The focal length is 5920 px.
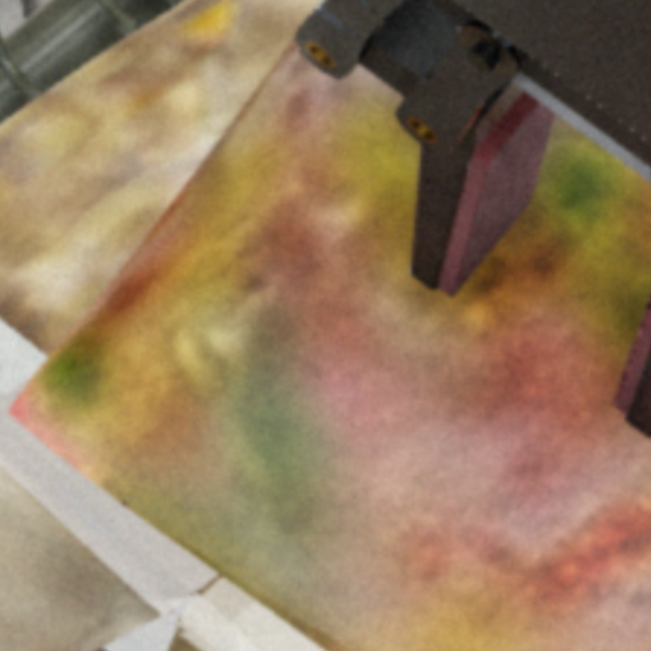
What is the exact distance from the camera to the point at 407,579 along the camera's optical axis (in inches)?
37.52

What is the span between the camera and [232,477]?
0.957 meters

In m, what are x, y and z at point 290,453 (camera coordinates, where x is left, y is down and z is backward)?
(0.006, 0.021, -0.957)

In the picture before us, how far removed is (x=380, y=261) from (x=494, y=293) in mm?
19

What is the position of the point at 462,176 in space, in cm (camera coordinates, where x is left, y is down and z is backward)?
(-2.1, -2.3, -91.8)

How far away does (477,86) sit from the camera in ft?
2.860

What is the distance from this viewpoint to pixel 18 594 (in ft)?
3.507

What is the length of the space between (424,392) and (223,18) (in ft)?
0.764

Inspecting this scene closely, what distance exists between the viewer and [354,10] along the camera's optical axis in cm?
87.9

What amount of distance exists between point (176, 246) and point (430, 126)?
0.295 ft

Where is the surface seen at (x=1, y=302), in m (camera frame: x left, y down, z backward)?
(0.062, -0.004, -1.138)

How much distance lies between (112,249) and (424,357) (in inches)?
7.40

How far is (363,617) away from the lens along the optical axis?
3.131 feet

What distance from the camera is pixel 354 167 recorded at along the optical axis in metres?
0.972

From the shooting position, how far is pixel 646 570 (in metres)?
0.949

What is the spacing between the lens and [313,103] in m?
0.980
